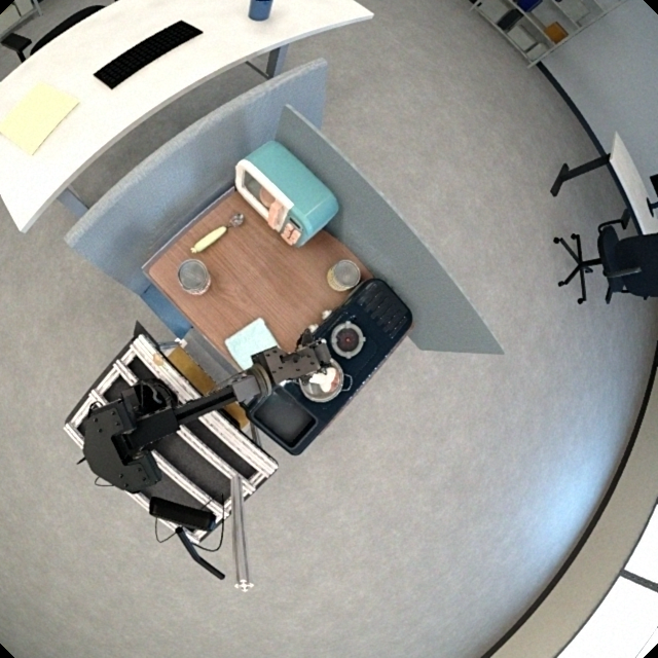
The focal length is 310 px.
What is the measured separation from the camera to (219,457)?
2.351ft

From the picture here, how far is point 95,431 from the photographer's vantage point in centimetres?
25.8

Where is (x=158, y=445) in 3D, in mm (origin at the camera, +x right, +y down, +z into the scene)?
(-428, 294, 673)

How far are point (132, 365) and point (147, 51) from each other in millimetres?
947

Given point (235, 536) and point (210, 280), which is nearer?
point (235, 536)

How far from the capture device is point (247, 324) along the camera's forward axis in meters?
0.714

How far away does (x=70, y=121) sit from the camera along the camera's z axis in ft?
1.758

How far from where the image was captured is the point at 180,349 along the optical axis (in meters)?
1.136

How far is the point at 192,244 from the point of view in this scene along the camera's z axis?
680 mm

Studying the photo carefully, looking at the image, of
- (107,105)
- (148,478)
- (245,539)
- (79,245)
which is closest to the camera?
(148,478)

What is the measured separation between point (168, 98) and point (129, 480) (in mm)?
914

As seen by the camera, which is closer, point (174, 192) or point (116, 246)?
point (116, 246)

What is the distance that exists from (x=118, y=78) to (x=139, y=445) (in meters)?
0.989

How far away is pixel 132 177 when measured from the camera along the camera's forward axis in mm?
501

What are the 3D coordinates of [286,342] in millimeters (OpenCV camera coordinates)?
(-101, 33, 739)

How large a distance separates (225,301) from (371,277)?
1.229 feet

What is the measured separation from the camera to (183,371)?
1136mm
